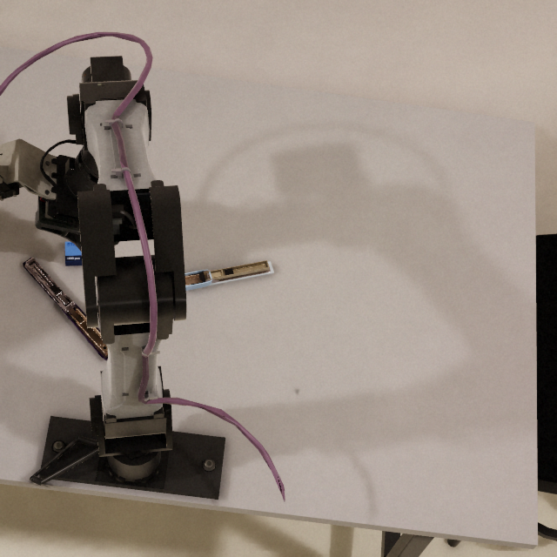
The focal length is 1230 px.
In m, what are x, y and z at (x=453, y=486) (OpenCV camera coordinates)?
(0.210, 0.250, 1.479)

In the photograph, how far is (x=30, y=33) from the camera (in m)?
1.676

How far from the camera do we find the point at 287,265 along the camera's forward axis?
1594mm

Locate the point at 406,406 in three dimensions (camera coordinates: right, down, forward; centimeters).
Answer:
(15.7, 15.7, 152.1)

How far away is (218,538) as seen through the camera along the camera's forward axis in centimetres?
217.0

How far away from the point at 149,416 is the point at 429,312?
0.438 meters

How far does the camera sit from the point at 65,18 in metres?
1.642

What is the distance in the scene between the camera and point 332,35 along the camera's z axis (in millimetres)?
1621

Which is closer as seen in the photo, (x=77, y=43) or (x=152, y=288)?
(x=152, y=288)

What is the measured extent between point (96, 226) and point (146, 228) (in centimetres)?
5.7

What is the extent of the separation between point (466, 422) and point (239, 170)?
1.478 feet

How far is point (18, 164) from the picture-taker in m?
1.371

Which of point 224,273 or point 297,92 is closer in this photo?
point 224,273

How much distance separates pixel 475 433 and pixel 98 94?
24.60 inches

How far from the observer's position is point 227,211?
63.86 inches

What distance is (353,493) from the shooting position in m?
1.462

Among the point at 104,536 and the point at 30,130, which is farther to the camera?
the point at 104,536
